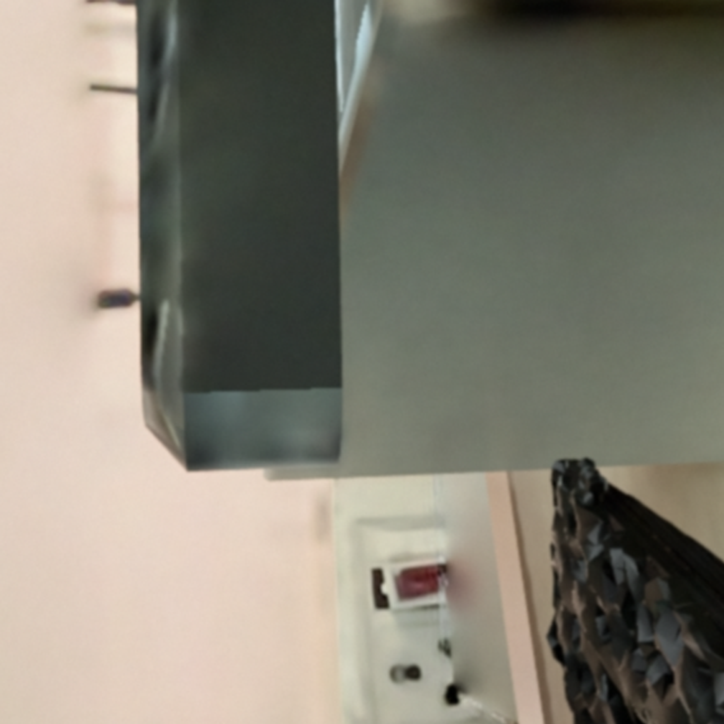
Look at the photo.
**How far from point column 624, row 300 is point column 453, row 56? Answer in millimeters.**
Around 95 mm.

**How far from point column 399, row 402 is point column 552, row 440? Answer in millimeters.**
Around 73 mm.

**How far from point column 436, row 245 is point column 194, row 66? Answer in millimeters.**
Around 82 mm.

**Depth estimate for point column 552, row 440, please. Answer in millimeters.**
Around 309 mm.

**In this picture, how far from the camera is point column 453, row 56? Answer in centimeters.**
Around 11.1 cm.

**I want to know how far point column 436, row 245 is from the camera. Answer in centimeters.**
Around 16.3 cm.

